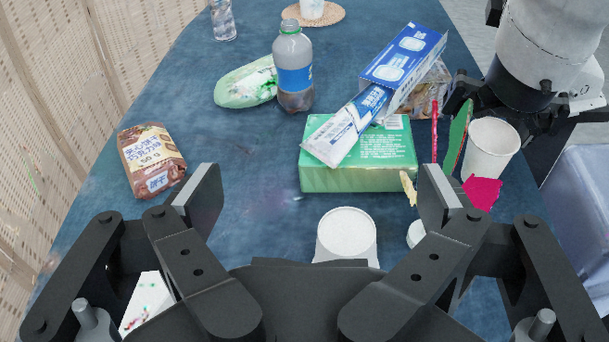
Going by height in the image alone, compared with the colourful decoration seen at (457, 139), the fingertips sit lower.
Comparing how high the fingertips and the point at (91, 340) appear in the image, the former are higher.
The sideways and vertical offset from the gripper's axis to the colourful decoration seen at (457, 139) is 12.7 centimeters to the right and 5.4 centimeters down.
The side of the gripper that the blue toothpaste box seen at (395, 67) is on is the right.
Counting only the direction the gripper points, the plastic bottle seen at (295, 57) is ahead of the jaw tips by 36.4 centimeters.
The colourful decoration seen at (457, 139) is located 22.3 centimeters from the end effector's fingertips.
